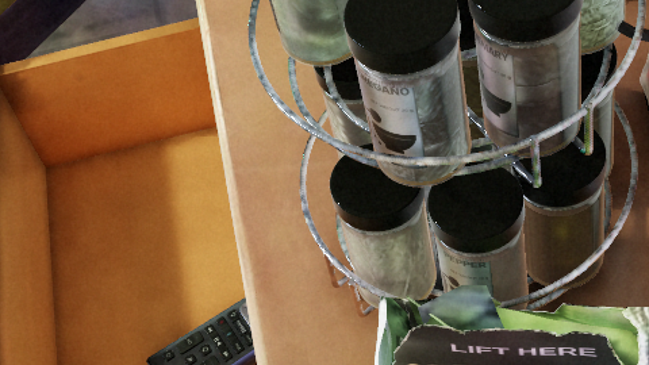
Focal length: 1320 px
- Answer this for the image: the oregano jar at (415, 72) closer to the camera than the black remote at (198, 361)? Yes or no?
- yes
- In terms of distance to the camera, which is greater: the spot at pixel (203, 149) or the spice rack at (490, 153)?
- the spot at pixel (203, 149)
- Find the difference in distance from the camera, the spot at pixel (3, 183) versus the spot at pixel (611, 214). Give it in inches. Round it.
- 11 inches
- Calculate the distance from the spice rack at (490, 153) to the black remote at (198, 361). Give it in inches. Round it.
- 19 inches
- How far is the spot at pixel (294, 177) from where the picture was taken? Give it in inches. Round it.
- 30 inches
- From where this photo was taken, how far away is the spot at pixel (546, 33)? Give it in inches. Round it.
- 20 inches
